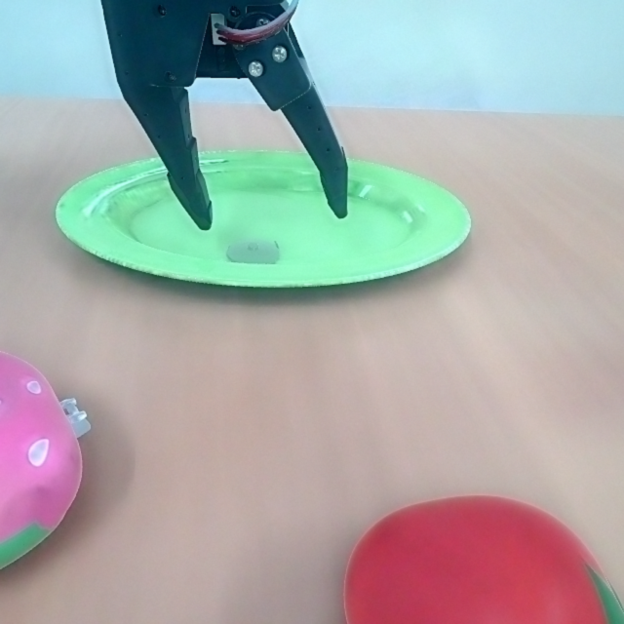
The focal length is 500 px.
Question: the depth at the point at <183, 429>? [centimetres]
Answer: 16.9cm

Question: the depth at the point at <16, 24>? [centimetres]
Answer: 43.6cm

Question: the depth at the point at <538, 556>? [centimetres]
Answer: 8.8cm

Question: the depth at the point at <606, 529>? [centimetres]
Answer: 15.1cm

